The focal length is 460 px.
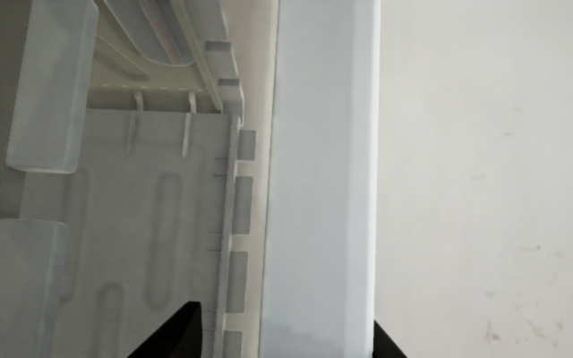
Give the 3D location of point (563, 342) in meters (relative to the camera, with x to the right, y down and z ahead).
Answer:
(0.294, 0.173, 0.485)

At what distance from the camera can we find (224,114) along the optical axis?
1.552 feet

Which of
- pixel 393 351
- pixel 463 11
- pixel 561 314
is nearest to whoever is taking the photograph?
pixel 393 351

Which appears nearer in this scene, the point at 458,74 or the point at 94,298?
the point at 94,298

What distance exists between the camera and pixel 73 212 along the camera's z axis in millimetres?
441

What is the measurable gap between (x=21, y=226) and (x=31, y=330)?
1.13 inches

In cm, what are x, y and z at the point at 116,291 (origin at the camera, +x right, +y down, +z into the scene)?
(-15.8, 10.5, 42.6)

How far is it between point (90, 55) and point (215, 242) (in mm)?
302

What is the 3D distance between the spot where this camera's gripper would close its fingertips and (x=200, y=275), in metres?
0.331

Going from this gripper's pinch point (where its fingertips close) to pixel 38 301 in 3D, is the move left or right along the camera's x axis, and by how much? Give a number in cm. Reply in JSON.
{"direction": "left", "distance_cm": 6.6}

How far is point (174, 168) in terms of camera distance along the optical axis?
44.2 cm

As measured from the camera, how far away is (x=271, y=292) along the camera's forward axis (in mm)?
81

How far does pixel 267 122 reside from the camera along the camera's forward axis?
0.518 metres

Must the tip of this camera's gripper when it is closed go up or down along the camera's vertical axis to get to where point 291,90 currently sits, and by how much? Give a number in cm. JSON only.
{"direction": "up", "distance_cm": 5.1}

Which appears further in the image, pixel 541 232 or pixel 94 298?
pixel 541 232

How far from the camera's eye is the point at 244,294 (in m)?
0.416

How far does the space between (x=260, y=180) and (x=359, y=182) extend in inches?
16.77

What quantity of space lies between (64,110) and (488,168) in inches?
18.76

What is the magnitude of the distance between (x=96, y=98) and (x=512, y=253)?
47.5cm

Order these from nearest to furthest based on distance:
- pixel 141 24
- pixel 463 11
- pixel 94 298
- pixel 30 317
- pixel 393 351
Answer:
pixel 393 351 < pixel 30 317 < pixel 141 24 < pixel 94 298 < pixel 463 11

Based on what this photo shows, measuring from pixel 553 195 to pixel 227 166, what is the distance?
361 millimetres

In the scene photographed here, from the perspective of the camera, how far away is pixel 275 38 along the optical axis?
533 millimetres

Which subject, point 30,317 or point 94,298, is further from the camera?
point 94,298

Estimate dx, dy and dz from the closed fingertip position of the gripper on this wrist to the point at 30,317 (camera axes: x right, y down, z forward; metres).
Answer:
(-0.068, 0.003, 0.018)

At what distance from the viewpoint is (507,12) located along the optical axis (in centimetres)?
54.0

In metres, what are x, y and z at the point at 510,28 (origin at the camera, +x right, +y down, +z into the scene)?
(0.264, -0.177, 0.537)

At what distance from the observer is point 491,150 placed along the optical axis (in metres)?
0.515
